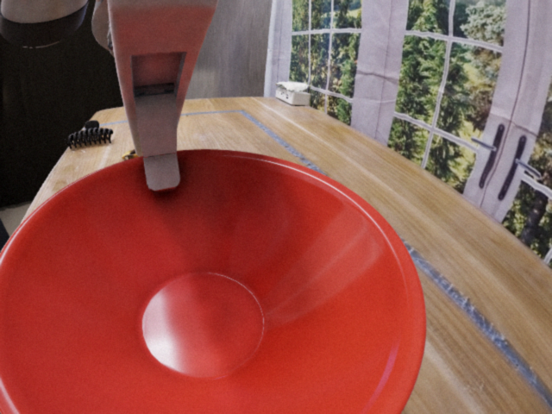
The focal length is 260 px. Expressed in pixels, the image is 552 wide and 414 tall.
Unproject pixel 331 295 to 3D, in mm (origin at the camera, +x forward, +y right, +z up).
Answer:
(103, 23, -37)

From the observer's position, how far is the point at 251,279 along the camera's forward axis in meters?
0.134

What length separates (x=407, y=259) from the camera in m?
0.086

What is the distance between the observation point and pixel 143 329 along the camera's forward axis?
0.103m

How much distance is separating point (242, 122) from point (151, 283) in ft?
1.827

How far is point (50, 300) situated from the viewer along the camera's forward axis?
0.235 feet

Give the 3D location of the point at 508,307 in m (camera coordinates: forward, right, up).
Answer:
(0.203, 0.272, -0.117)

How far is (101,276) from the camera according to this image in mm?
103

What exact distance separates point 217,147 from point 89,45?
1.721 meters

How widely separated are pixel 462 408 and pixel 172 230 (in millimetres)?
250

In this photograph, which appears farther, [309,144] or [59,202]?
[309,144]

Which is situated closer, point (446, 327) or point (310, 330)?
point (310, 330)

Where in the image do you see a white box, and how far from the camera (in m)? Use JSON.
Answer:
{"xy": [291, 99], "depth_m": 0.837}

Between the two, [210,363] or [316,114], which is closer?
[210,363]

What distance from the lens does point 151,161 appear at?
0.403ft

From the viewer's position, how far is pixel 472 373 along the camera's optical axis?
0.484ft

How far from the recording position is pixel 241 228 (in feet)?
0.473

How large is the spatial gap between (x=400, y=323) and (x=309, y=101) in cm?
89.3
